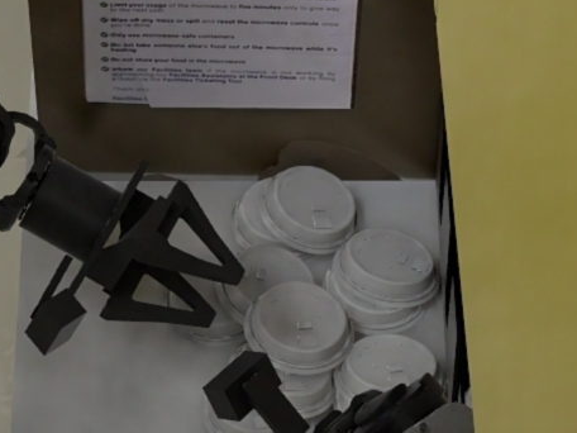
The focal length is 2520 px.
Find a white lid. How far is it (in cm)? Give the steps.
Location: (378, 277)
Edge pixels: (333, 267), (436, 267)
Apparent size = 436 - 333 = 103 px
True size ≈ 8.0 cm
Distance from the camera = focal length * true size / apparent size = 2520 * 8.0 / 103 = 195.7 cm
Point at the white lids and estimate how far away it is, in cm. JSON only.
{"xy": [306, 220], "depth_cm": 200.5}
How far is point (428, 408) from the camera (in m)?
1.488
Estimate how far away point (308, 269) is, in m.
1.984
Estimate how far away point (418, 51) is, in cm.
195.1
